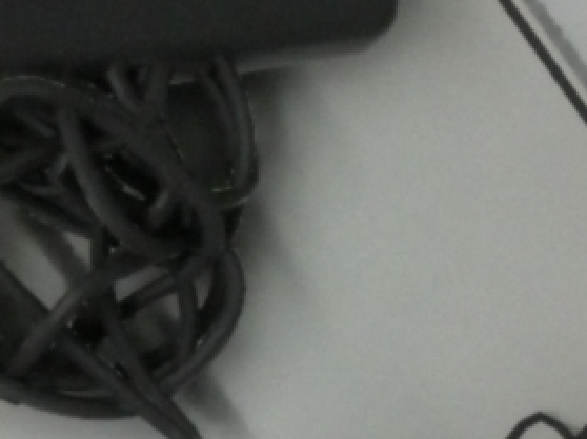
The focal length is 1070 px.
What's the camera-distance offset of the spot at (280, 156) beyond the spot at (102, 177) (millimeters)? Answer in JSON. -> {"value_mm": 40}
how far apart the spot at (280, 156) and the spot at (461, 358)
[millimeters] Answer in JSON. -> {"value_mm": 71}
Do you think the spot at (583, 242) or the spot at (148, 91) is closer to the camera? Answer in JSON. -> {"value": "spot at (148, 91)"}
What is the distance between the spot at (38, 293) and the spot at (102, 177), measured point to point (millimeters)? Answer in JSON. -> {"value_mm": 39}
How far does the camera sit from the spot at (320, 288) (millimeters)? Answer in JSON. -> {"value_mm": 279}
